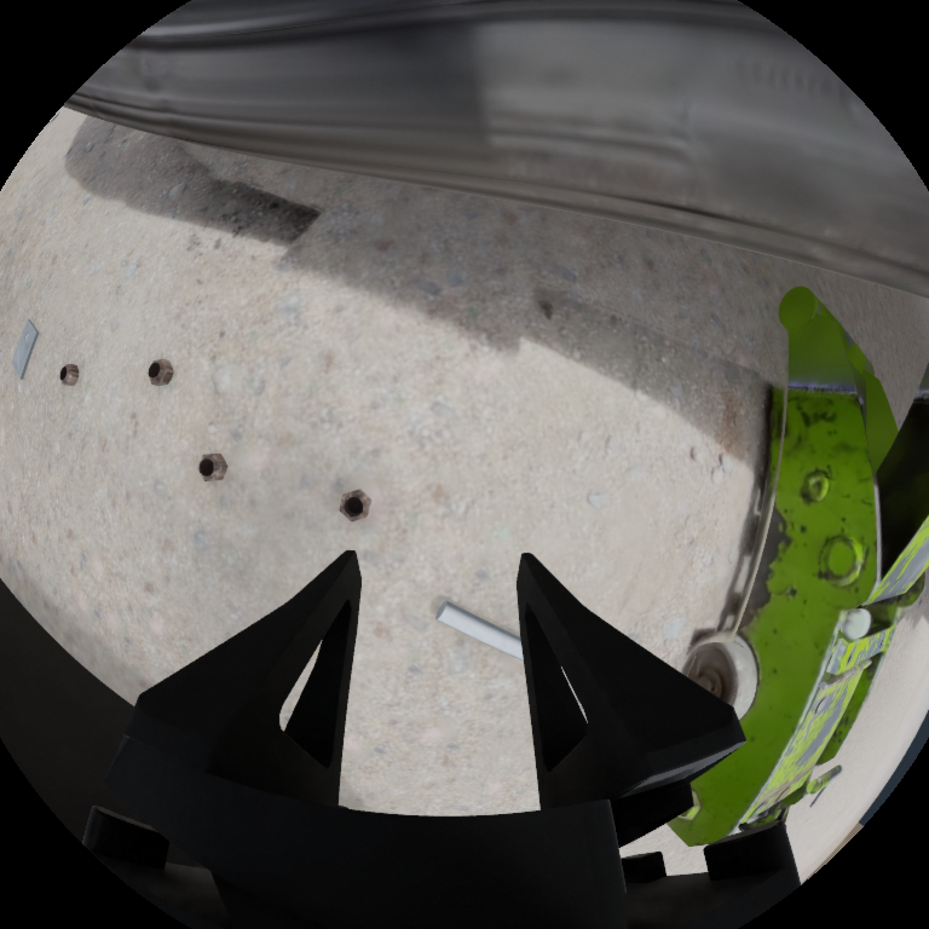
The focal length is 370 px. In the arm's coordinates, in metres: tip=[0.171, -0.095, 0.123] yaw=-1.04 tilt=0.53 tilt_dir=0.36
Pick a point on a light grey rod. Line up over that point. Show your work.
Light grey rod: pixel (509, 641)
Where the gripper would land: (423, 507)
Error right in the picture ~ 0.060 m
Error up in the picture ~ -0.098 m
Picture right, in the arm's axes = (cos(yaw), sin(yaw)) = (cos(-1.04), sin(-1.04)) = (0.506, -0.862)
Picture up, in the arm's axes = (-sin(yaw), cos(yaw)) = (0.862, 0.506)
Move = error right * picture right + error up * picture up = 0.060 * (0.506, -0.862) + (-0.098) * (0.862, 0.506) = (-0.054, -0.101) m
Goal = tip + move = (0.171, -0.095) + (-0.054, -0.101) = (0.117, -0.196) m
Distance to move = sqrt((-0.054)**2 + (-0.101)**2) = 0.115 m
Lined up before moving (within 0.02 m)? 0.115 >= 0.02, so no
